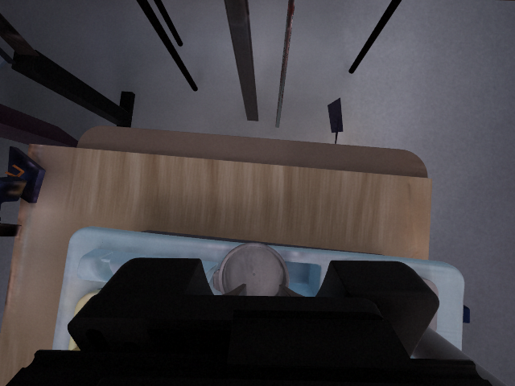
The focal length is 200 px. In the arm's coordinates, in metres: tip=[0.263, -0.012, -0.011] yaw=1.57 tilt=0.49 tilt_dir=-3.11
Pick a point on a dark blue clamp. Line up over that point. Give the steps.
Dark blue clamp: at (17, 183)
Spot straight below the gripper: (263, 270)
Gap right in the picture ≈ -0.330 m
Gap up in the picture ≈ 0.091 m
Picture right, in the arm's axes = (cos(yaw), sin(yaw)) = (cos(1.57), sin(1.57)) = (0.001, 1.000)
Picture up, in the arm's axes = (-sin(yaw), cos(yaw)) = (-1.000, 0.001)
Move = gap right × picture right + gap up × picture up = -0.330 × (0.001, 1.000) + 0.091 × (-1.000, 0.001) = (-0.091, -0.330) m
Target = tip + move = (0.263, -0.012) + (-0.091, -0.330) = (0.172, -0.342) m
Length of the move = √((-0.091)² + (-0.330)²) = 0.342 m
Lined up already (within 0.02 m)? 0.342 ≥ 0.02, so no
